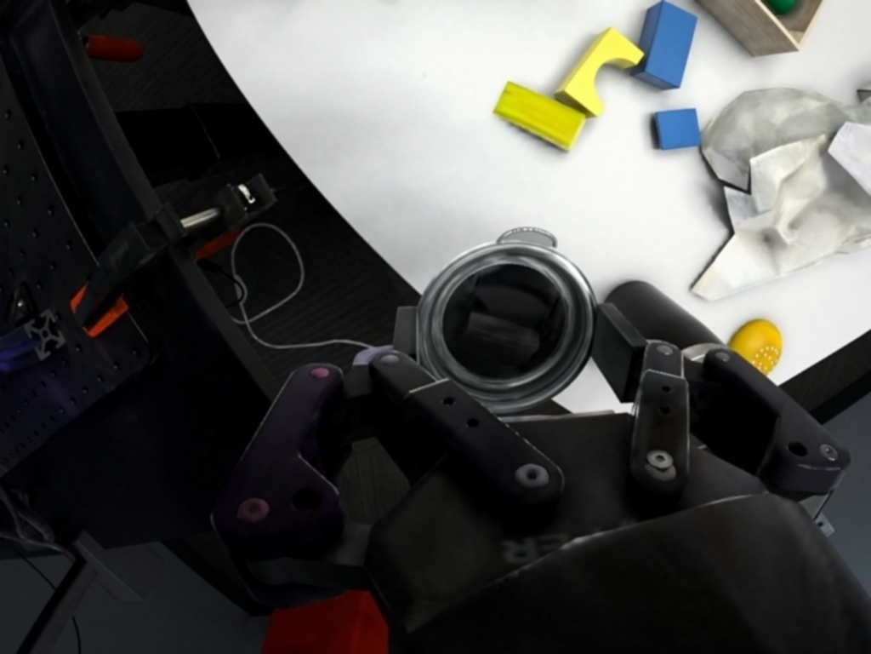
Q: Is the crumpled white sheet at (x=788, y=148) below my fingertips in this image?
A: Nope.
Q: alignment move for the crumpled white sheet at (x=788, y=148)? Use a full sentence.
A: For the TCP to aim directly at the crumpled white sheet at (x=788, y=148), the required in-plane correction is 0.218 metres to the right and 0.088 metres up.
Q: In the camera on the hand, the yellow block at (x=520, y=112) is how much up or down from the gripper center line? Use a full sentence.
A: The up/down move of the end effector in its own frame that lines it up with the yellow block at (x=520, y=112) is 0.086 metres up.
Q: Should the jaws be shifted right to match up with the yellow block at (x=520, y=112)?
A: Yep
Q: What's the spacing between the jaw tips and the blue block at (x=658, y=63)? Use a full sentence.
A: Right now, the blue block at (x=658, y=63) is 0.228 metres from the gripper tips.
